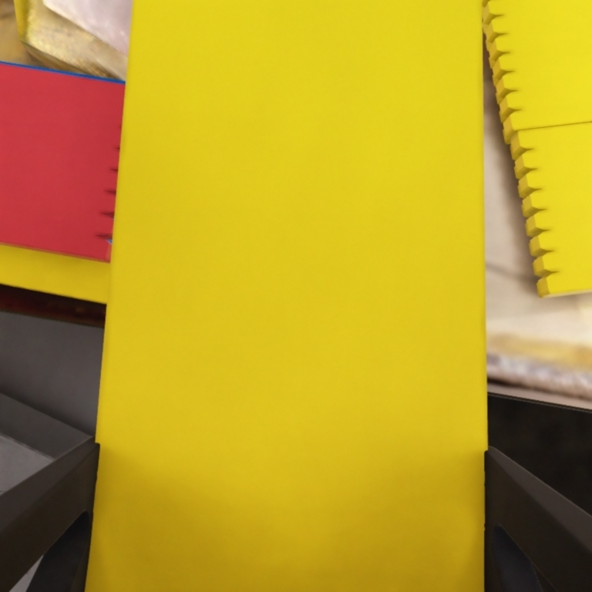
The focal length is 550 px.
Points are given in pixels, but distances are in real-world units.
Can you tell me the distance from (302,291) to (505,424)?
476 millimetres

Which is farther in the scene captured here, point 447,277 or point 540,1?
point 540,1

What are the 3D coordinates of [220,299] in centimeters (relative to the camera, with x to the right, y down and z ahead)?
(-1.5, 0.1, 10.8)

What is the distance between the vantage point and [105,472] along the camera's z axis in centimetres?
10.3

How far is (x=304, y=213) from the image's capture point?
0.363 ft

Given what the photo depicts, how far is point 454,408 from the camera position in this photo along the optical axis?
0.346 ft

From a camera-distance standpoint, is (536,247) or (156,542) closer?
(156,542)

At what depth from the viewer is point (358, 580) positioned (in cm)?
10.1

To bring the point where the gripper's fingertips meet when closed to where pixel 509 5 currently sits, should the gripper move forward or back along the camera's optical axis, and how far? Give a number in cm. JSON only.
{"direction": "forward", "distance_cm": 14.2}

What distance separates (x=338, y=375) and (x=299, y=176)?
4.1 cm

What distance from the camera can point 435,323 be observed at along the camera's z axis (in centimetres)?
10.8

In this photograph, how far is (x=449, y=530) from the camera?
102 millimetres

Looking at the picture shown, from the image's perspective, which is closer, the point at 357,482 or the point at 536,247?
the point at 357,482

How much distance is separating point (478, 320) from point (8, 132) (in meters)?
0.21

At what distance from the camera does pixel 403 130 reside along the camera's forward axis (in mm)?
113

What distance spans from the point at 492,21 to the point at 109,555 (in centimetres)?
26.4

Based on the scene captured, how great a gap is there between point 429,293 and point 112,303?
0.06 meters

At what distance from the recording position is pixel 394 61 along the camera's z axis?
0.12 m

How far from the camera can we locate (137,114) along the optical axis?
0.371ft

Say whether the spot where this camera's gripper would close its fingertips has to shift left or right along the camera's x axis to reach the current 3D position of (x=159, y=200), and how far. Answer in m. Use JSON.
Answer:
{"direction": "left", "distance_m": 0.027}

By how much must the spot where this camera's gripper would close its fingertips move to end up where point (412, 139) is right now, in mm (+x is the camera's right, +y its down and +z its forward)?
(25, -67, 1)

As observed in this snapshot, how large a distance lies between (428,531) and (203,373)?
52mm

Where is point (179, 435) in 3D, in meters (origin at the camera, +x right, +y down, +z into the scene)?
(-0.022, 0.027, 0.104)

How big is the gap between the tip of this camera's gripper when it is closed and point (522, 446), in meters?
0.47

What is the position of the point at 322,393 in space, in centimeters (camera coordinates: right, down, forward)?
(0.5, 1.9, 10.6)
